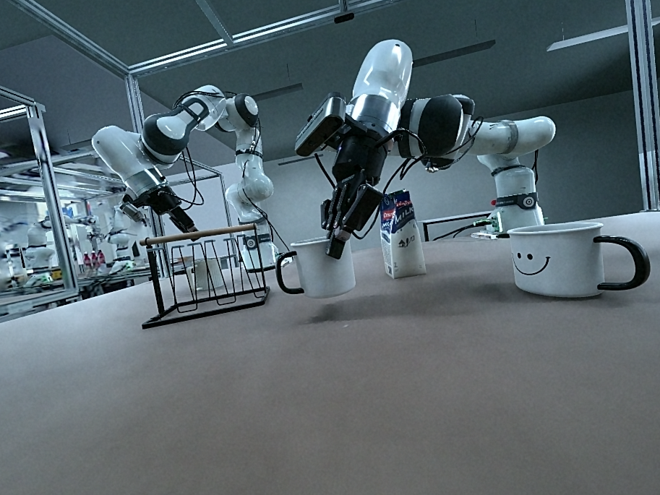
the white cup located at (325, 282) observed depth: 313 millimetres
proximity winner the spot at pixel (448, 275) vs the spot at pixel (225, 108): the spot at pixel (448, 275)
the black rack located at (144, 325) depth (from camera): 415 millimetres
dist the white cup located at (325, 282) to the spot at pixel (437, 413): 189 millimetres
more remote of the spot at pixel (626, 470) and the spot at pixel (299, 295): the spot at pixel (299, 295)
